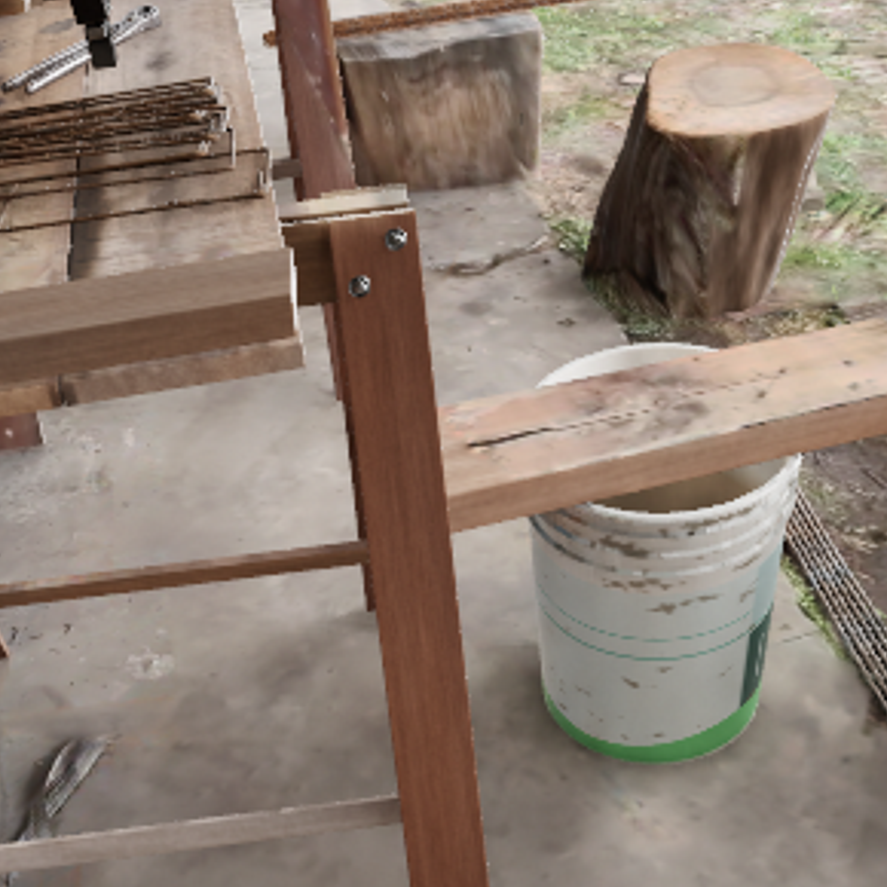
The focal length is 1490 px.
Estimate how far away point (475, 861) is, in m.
1.418
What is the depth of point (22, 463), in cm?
228.9
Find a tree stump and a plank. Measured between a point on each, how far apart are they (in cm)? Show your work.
Tree stump: pixel (686, 145), depth ~ 230.0 cm
Plank: pixel (573, 460), depth ~ 144.1 cm
Offset in the image plane ~ 60.2 cm
Depth offset = 230.0 - 144.1 = 85.9 cm
Straight-line distance = sqrt(offset in the image plane**2 + depth offset**2) = sqrt(60.2**2 + 85.9**2) = 104.9 cm
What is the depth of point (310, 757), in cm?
173.7
